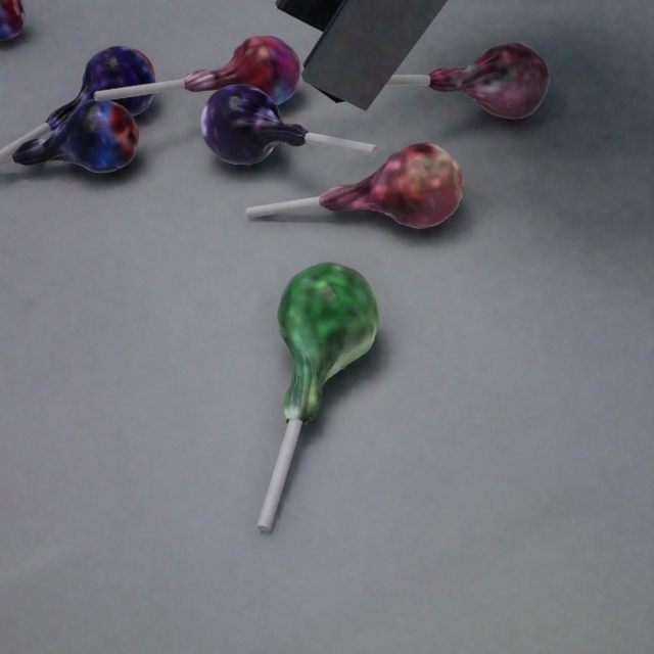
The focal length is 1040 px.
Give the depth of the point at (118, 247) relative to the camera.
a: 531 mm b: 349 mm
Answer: b
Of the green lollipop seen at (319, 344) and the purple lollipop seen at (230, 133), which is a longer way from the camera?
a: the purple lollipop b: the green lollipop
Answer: a
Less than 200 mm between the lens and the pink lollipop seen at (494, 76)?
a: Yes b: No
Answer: b
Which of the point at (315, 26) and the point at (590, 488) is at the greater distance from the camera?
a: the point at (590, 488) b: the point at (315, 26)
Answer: b
